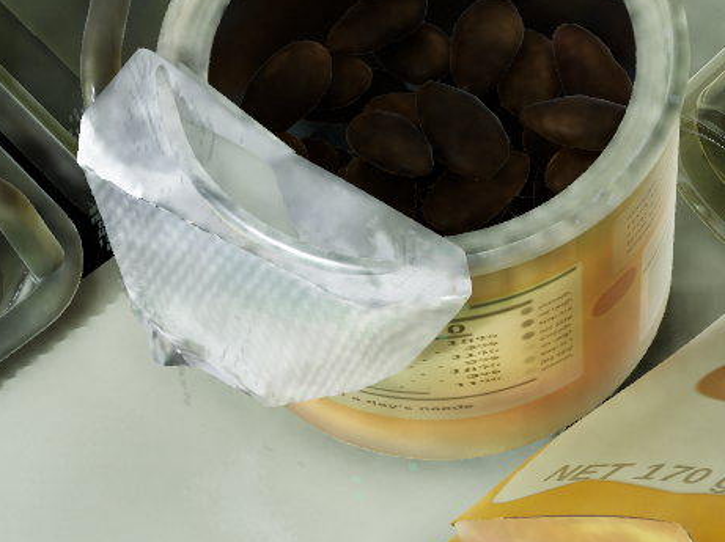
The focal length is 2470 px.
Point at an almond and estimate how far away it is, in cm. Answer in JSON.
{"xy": [288, 82], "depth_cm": 42.7}
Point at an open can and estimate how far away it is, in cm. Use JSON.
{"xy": [392, 314], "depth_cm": 36.9}
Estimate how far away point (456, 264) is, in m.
0.367
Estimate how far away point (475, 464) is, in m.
0.429
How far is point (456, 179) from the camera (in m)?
0.421
